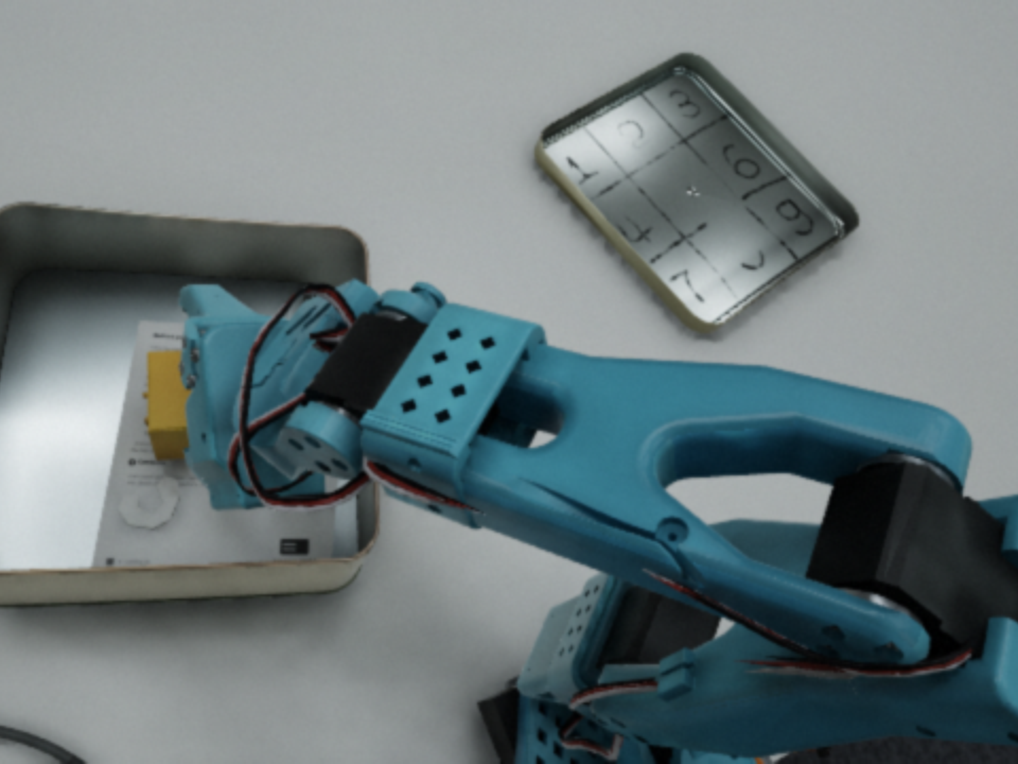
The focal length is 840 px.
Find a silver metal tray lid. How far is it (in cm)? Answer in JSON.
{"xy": [667, 145], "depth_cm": 58.1}
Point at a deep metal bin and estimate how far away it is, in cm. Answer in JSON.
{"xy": [1, 433], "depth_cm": 39.1}
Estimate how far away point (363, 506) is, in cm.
40.4
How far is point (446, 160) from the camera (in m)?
0.53
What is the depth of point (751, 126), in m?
0.61
